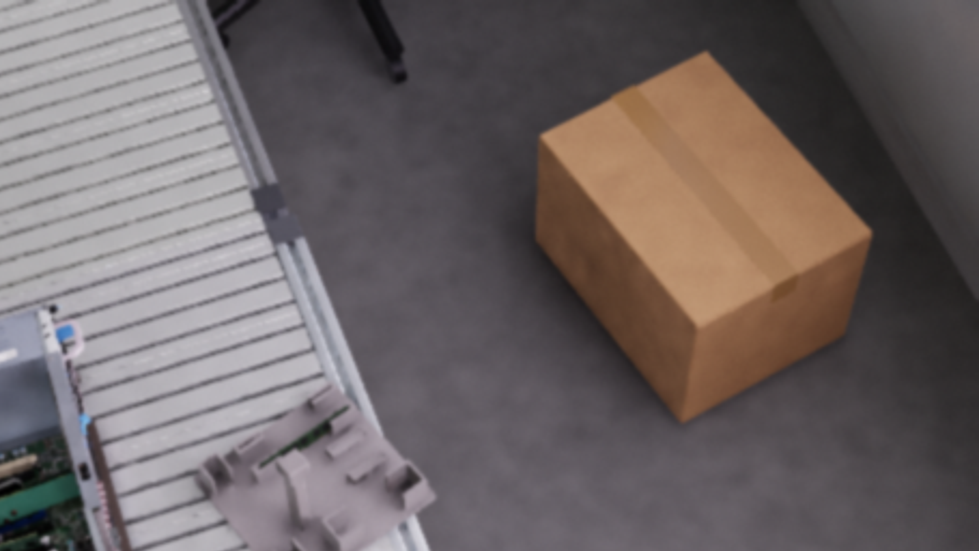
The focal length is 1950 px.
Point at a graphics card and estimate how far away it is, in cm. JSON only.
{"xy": [7, 500], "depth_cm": 231.6}
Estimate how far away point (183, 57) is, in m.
2.752
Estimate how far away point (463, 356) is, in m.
3.425
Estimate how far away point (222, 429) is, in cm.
243.6
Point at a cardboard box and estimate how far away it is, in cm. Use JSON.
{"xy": [663, 209], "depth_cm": 317.6}
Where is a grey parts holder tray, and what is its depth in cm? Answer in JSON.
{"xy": [274, 504], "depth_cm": 237.0}
